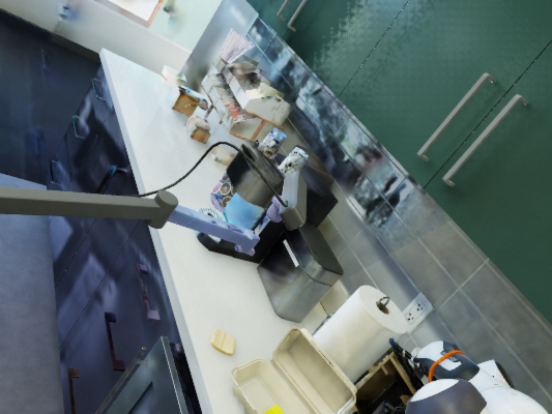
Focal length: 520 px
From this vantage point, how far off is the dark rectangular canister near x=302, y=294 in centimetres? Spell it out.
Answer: one hundred fifty-two centimetres
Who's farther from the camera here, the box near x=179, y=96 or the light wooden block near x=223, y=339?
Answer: the box
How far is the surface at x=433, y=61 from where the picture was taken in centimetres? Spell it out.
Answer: one hundred twenty-seven centimetres
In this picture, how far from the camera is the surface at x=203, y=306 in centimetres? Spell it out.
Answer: one hundred thirty-nine centimetres
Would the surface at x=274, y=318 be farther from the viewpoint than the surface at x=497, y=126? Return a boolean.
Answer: true
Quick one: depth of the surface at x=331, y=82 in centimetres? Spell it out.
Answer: one hundred fifty-four centimetres
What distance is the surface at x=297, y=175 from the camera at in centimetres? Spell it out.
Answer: eighty-eight centimetres
